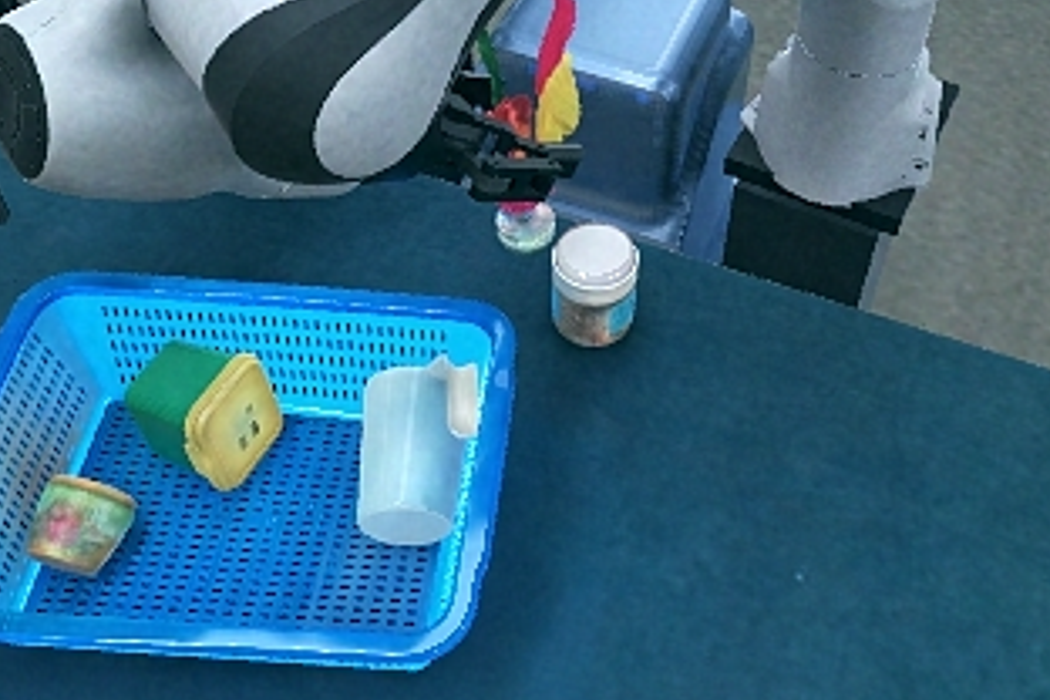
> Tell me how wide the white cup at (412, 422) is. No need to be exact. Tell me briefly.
Maybe 3 inches.
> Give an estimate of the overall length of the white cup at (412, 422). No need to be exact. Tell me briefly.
About 5 inches.
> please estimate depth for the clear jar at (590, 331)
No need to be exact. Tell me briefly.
It's roughly 39 inches from the lens.
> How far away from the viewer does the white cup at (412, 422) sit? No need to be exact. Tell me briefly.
The white cup at (412, 422) sits about 34 inches away.
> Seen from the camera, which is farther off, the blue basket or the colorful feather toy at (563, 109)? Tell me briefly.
My answer is the blue basket.
